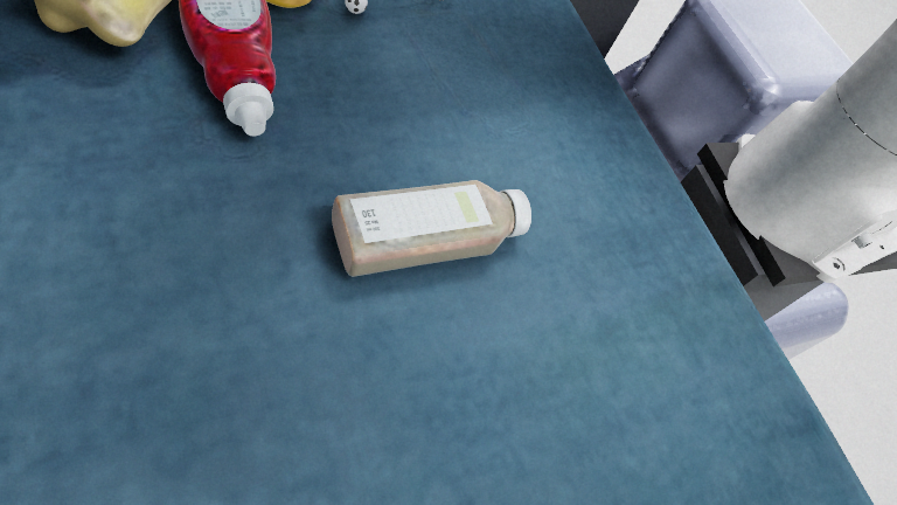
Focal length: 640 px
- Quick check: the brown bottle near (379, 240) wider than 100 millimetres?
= no
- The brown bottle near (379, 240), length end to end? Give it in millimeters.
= 151
